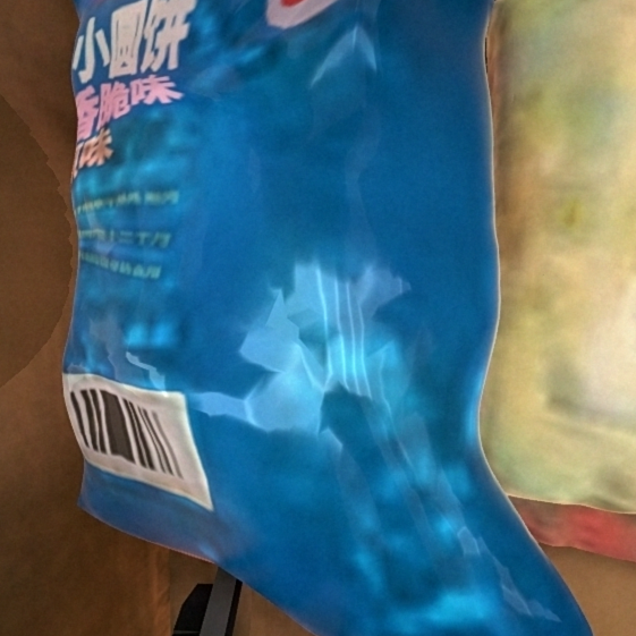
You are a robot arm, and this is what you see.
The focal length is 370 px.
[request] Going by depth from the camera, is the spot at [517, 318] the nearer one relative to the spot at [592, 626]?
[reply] yep
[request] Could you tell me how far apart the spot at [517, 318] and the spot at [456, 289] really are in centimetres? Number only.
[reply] 3.6
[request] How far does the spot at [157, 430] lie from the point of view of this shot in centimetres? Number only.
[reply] 6.9
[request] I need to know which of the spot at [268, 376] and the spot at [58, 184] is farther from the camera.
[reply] spot at [58, 184]
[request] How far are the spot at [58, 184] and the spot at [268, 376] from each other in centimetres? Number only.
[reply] 9.8
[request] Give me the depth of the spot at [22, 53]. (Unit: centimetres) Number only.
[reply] 9.6
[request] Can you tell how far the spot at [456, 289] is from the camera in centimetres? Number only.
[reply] 6.4
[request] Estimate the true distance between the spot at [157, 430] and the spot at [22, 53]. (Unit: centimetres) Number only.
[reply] 11.2
